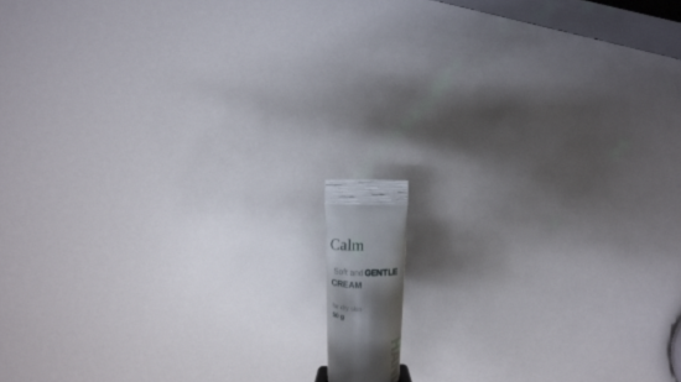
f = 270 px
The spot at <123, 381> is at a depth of 20 centimetres.
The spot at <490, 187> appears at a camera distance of 19 centimetres.
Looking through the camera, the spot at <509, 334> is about 18 centimetres away.
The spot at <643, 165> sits 18 centimetres from the camera.
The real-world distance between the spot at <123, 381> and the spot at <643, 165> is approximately 41 centimetres.
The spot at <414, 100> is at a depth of 20 centimetres.
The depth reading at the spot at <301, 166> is 20 centimetres.
